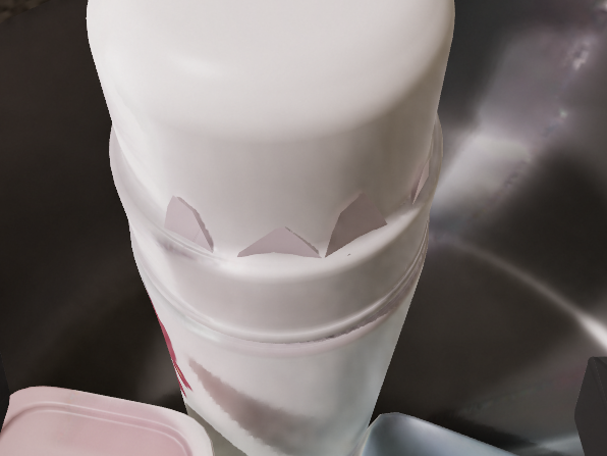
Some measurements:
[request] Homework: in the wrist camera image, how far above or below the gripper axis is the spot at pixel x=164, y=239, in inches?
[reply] 0.9 in up.
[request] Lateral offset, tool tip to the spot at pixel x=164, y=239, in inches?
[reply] 0.8 in left.
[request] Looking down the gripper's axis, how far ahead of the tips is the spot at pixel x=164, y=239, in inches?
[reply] 0.3 in.
